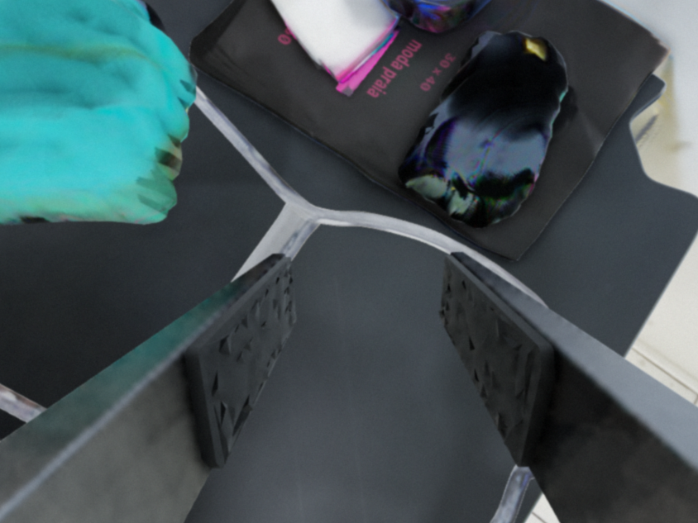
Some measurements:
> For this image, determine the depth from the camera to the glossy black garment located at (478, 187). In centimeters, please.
25.1
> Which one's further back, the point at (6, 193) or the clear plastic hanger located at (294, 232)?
clear plastic hanger located at (294, 232)
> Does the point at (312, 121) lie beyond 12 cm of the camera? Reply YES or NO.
YES
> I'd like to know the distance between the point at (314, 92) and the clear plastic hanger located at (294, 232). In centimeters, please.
15.1
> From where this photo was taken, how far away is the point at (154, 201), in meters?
0.162
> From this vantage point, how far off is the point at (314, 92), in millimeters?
303
